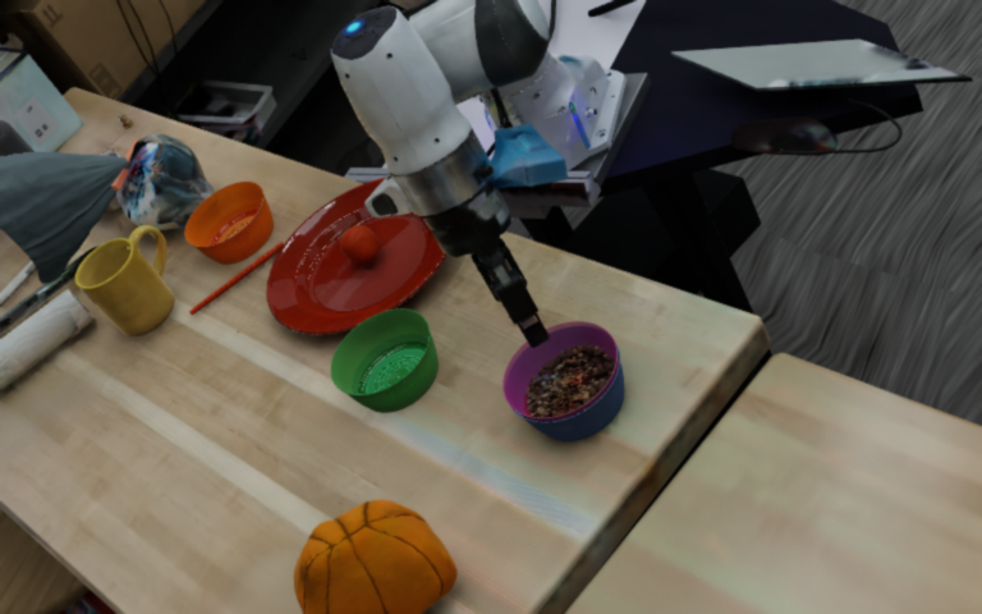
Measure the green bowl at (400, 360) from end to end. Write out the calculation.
True size: about 11.6 cm
Edge pixels: (353, 397), (428, 322)
Size in the image = sqrt((428 - 353)^2 + (397 - 322)^2) = 106 px
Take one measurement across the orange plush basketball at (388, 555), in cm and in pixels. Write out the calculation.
True size: about 13.8 cm
Edge pixels: (297, 555), (452, 555)
Size in the image = 452 - 297 = 155 px
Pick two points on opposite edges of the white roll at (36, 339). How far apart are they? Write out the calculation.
True size: about 5.2 cm
Edge pixels: (23, 322), (47, 354)
Size in the image = sqrt((47 - 23)^2 + (354 - 322)^2) = 40 px
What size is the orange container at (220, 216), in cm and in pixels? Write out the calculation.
True size: about 11.5 cm
Edge pixels: (191, 244), (268, 206)
Size in the image = sqrt((268 - 191)^2 + (244 - 206)^2) = 86 px
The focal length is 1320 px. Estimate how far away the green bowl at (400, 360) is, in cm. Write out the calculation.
Distance = focal length * true size / size in the image = 1320 * 11.6 / 106 = 144.5 cm
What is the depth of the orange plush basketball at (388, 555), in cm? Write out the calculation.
Distance = focal length * true size / size in the image = 1320 * 13.8 / 155 = 117.5 cm
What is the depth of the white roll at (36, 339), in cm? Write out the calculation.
Distance = focal length * true size / size in the image = 1320 * 5.2 / 40 = 171.6 cm
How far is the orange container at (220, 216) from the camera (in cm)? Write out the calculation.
Distance = focal length * true size / size in the image = 1320 * 11.5 / 86 = 176.5 cm
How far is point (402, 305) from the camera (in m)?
1.536
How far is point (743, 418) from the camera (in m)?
1.217
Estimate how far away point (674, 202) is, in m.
2.171
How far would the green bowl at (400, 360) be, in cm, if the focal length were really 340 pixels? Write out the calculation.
Distance = focal length * true size / size in the image = 340 * 11.6 / 106 = 37.2 cm
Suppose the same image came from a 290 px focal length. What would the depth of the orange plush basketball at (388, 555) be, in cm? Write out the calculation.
Distance = focal length * true size / size in the image = 290 * 13.8 / 155 = 25.8 cm
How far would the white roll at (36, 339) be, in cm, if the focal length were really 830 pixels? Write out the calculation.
Distance = focal length * true size / size in the image = 830 * 5.2 / 40 = 107.9 cm
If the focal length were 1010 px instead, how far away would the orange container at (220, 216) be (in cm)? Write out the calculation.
Distance = focal length * true size / size in the image = 1010 * 11.5 / 86 = 135.1 cm
